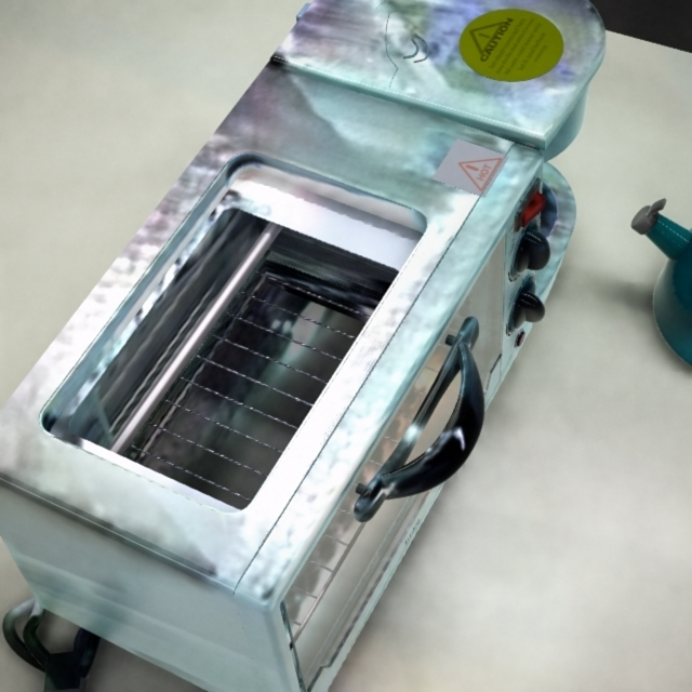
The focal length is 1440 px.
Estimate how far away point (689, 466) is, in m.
0.930
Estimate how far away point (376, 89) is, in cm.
84.9
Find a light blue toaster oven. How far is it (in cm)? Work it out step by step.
Position in the image: (343, 407)
Endpoints: (134, 235), (476, 443)
Apparent span = sqrt((476 - 134)^2 + (443 - 235)^2) = 400 px
True span: about 22.4 cm
Distance = focal length * true span / apparent span = 1440 * 22.4 / 400 = 80.6 cm
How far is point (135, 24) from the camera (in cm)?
119.6
